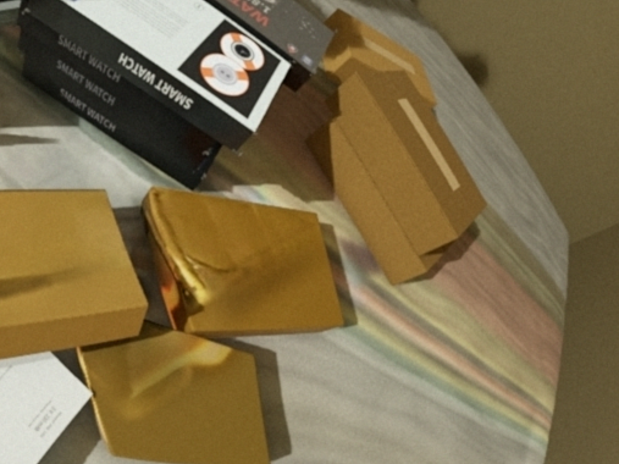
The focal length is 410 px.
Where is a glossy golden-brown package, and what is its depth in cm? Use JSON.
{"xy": [261, 272], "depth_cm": 32.3}
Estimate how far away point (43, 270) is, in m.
0.18
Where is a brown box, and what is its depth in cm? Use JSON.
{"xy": [154, 399], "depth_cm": 23.2}
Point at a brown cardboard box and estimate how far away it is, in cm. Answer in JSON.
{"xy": [442, 208], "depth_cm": 40.8}
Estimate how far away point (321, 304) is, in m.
0.35
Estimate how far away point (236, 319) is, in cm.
29.1
